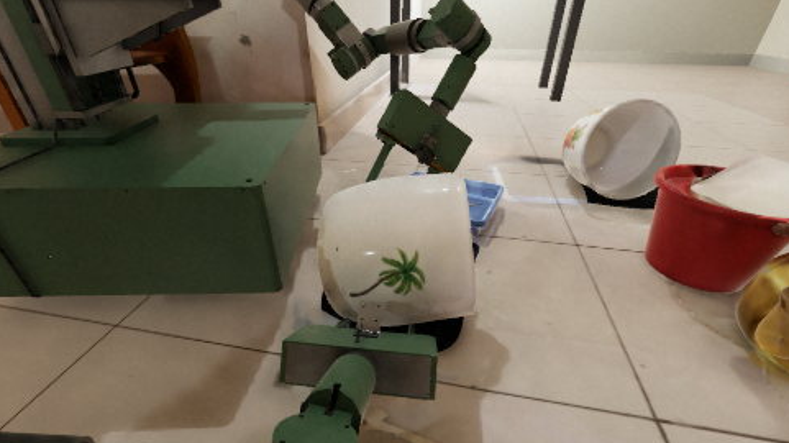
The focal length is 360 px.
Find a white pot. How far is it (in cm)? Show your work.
Position in the image: (399, 250)
Edges: (318, 258), (472, 243)
Size in pixels = sqrt((472 - 318)^2 + (258 - 243)^2) = 155 px
True size: about 20.0 cm
Distance from the camera = focal length * true size / size in pixels = 360 * 20.0 / 155 = 46.5 cm
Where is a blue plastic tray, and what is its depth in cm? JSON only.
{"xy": [487, 199], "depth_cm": 94.8}
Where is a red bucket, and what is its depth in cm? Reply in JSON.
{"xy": [679, 220], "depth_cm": 63.3}
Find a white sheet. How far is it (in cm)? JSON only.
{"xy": [775, 189], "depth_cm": 60.3}
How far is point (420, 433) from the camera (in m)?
0.44
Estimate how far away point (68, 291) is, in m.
0.57
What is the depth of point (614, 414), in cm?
45.9
